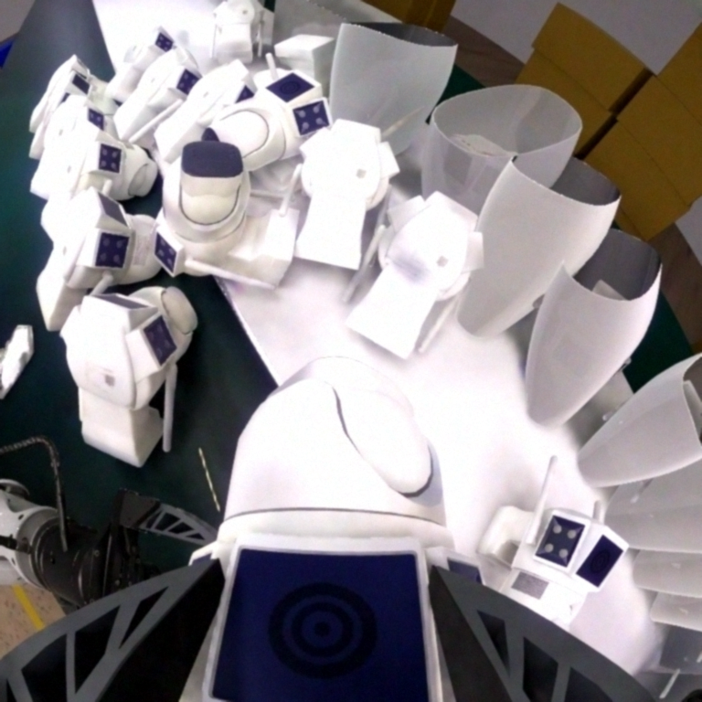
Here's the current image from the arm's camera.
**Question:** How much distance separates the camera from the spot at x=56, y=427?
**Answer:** Looks like 33.2 centimetres.

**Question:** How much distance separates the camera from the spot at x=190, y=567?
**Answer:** Looks like 6.6 centimetres.

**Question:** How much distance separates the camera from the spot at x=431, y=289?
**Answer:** Looks like 34.7 centimetres.

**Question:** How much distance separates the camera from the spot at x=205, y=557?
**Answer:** Looks like 9.2 centimetres.

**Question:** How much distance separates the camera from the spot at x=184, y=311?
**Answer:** Looks like 35.3 centimetres.

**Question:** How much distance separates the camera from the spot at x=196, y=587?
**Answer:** Looks like 6.0 centimetres.

